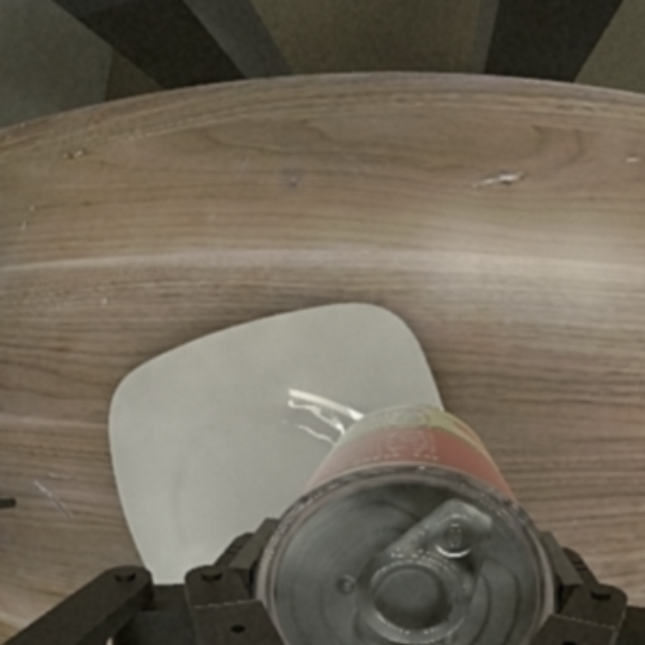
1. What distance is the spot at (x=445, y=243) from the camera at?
~28.4 centimetres
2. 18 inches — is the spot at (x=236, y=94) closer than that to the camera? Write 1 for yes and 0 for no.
1
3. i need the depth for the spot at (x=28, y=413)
~34.0 centimetres
